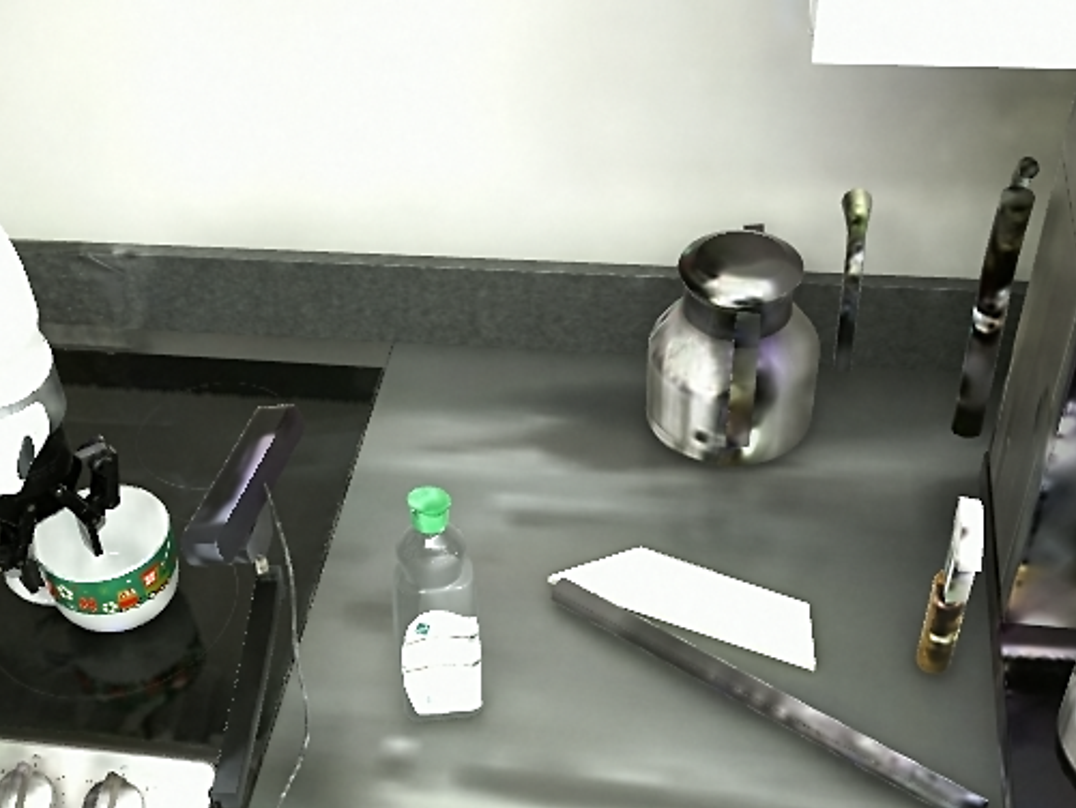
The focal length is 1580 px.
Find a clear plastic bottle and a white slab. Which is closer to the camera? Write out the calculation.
Clear plastic bottle: at (424, 647), depth ≈ 127.2 cm
White slab: at (664, 576), depth ≈ 140.9 cm
Comparison: 127.2 < 140.9
Closer to the camera: clear plastic bottle
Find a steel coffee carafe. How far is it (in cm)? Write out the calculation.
Position in the image: (699, 405)
Edges: (733, 230), (733, 466)
Apparent size = 466 − 230 = 236 px
Physical size ≈ 22.1 cm
Distance = focal length × physical size / apparent size = 1580 × 22.1 / 236 = 148.0 cm
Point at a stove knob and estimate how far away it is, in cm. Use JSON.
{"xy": [24, 789], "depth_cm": 130.8}
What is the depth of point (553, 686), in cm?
135.7
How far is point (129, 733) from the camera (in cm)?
134.8
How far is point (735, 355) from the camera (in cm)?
140.0
